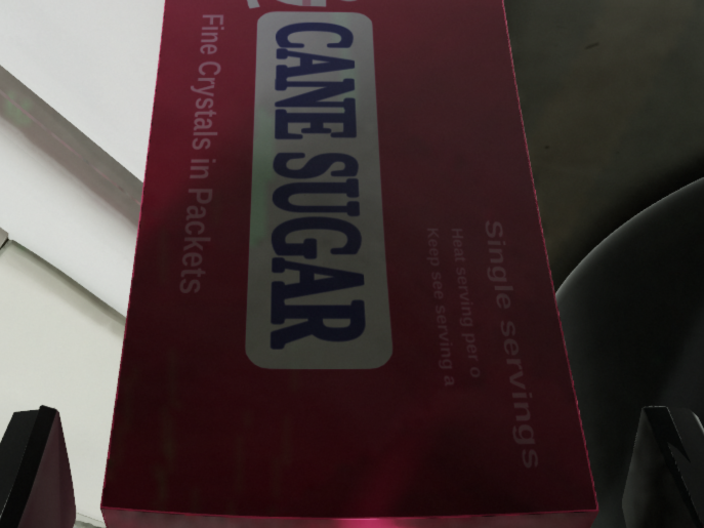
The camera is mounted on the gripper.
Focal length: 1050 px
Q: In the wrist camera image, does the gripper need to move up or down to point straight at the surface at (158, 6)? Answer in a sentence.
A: Per the wrist feed, pointing the jaws at the surface at (158, 6) needs a move up.
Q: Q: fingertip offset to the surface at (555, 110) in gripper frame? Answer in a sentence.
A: In the tool frame, the surface at (555, 110) is offset from the fingertips by 58 millimetres right, 2 millimetres up and 128 millimetres forward.
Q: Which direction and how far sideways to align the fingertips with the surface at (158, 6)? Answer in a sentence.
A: Laterally, the surface at (158, 6) lies away from the gripper tips by 44 millimetres left.
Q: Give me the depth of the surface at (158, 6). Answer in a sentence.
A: The depth of the surface at (158, 6) is 252 millimetres.
